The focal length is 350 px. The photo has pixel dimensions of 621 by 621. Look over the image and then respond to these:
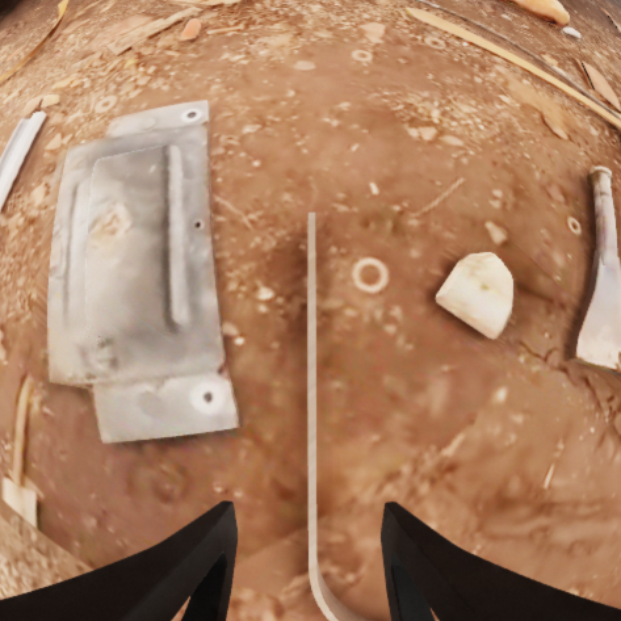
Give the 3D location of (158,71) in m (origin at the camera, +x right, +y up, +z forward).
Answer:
(-0.110, 0.172, 0.198)

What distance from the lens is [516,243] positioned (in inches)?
6.34

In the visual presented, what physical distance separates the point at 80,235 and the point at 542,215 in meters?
0.25

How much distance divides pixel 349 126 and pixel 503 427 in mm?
174

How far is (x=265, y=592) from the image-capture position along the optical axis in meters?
0.12

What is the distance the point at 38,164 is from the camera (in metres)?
0.18

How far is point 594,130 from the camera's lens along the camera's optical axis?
7.37 inches

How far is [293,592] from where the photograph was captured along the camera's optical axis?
4.76 inches

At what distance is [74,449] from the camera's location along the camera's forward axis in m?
0.14

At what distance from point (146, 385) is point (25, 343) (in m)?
0.09

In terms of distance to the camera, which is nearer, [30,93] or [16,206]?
[16,206]

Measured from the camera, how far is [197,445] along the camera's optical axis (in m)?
0.14

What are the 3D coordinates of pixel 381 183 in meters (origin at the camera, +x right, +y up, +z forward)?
(0.036, 0.065, 0.169)

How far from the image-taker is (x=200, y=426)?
0.442 feet

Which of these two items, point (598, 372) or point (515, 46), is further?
point (515, 46)

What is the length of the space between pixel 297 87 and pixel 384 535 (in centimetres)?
22.7
